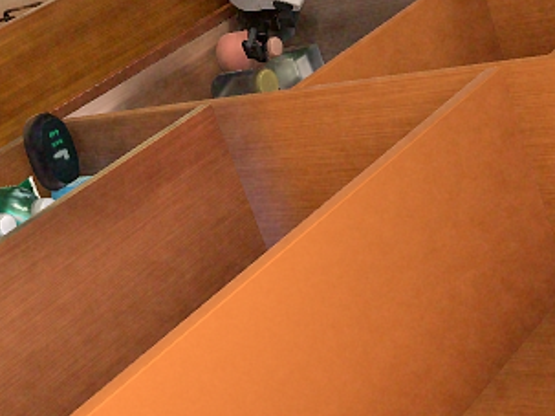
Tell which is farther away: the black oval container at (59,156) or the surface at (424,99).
The black oval container at (59,156)
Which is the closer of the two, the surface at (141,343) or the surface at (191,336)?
The surface at (191,336)
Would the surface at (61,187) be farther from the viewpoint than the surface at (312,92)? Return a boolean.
True
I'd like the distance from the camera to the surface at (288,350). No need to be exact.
About 1.1 m
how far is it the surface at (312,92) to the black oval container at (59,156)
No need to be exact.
About 0.5 m
